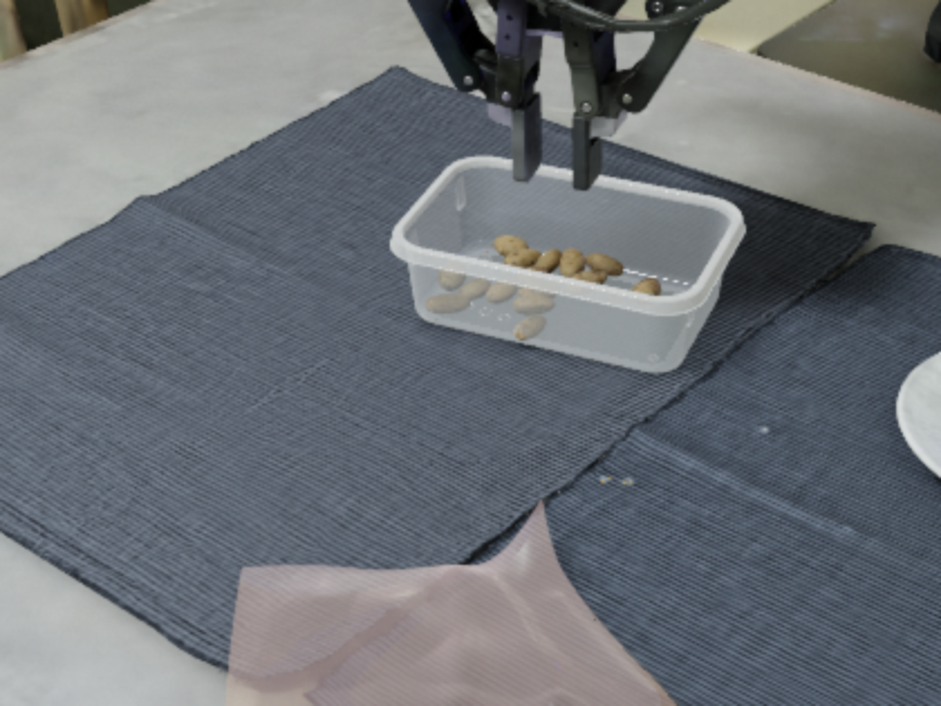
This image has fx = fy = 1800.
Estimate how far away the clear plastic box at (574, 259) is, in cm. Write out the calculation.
Physical span ≈ 15.7 cm
Opposite edges: (401, 220), (719, 293)
Span in pixels = sqrt((719 - 401)^2 + (293 - 220)^2) = 326 px
Distance from the camera = focal length * physical span / span in pixels = 1800 * 15.7 / 326 = 86.7 cm
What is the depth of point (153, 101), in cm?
112.4
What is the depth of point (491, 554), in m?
0.738
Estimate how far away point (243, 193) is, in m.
1.011
